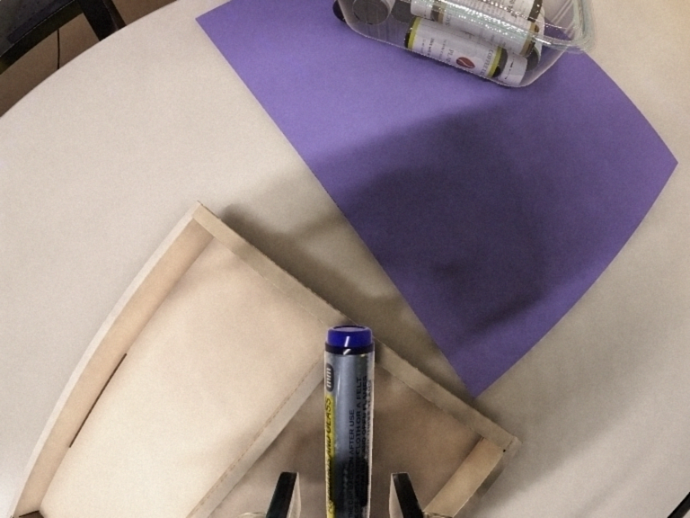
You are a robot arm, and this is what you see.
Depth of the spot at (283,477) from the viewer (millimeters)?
116 mm
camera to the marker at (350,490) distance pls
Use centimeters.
11.1 cm
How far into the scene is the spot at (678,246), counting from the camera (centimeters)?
16.8 cm
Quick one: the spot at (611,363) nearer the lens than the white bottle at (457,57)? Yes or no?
yes
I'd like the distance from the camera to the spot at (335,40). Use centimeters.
20.4 cm
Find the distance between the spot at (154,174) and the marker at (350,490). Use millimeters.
195 mm
